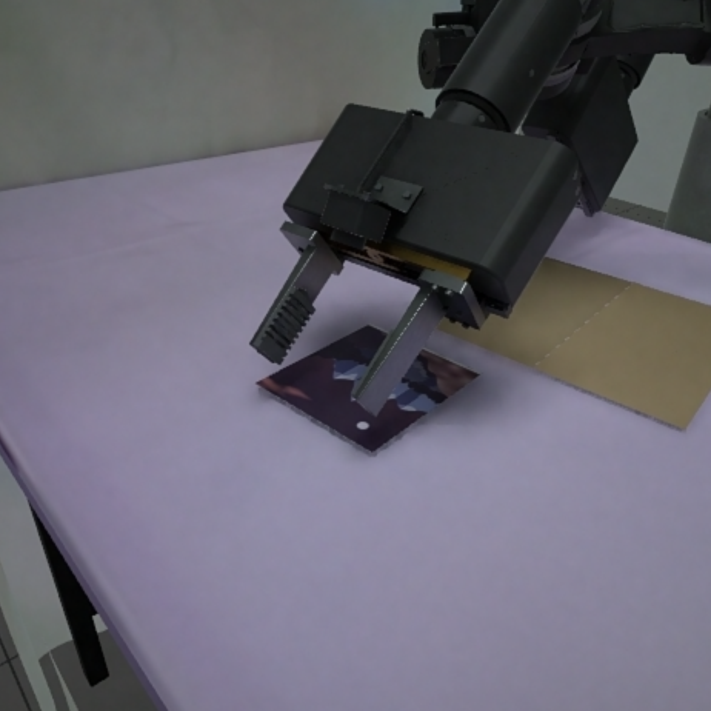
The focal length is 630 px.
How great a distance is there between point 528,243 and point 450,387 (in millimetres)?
105

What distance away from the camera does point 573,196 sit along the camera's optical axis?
1.037ft

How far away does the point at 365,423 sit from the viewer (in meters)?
0.336

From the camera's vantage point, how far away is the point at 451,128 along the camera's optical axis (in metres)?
0.330

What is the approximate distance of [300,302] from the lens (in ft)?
1.135

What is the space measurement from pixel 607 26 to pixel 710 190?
34.4cm

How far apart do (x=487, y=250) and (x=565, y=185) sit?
54mm

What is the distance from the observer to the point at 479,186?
0.307 metres

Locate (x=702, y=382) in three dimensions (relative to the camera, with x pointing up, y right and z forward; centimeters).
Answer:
(-1.6, 21.2, 38.5)

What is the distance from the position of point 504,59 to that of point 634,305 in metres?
0.224

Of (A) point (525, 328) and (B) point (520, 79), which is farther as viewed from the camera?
(A) point (525, 328)

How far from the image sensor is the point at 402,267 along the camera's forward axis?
330mm

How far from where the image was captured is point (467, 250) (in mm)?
295

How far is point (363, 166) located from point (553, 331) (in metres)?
0.181

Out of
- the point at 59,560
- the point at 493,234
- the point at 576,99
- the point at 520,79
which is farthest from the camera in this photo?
the point at 59,560

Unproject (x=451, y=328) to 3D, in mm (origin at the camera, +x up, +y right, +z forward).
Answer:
(19, 66, 433)

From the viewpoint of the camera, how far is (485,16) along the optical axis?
0.811 metres

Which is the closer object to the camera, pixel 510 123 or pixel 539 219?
pixel 539 219

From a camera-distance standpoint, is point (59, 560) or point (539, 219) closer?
point (539, 219)

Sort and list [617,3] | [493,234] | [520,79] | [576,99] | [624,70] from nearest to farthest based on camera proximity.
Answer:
[493,234] → [520,79] → [617,3] → [576,99] → [624,70]

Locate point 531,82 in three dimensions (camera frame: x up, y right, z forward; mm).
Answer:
(149, 96, 345)

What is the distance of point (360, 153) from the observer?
1.145 ft

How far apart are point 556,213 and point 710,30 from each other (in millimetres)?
206
